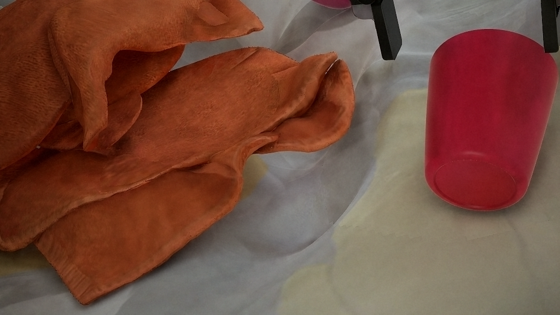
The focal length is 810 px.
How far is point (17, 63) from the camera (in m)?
0.63
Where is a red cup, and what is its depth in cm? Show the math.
Position in the image: (494, 95)
Edge pixels: (460, 207), (504, 30)
Apparent span = sqrt((504 - 460)**2 + (207 - 30)**2) = 182 px
Real span ~ 10.4 cm
Depth = focal length * real span / apparent span = 810 * 10.4 / 182 = 46.3 cm
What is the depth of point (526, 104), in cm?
44.6
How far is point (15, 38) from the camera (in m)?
0.66
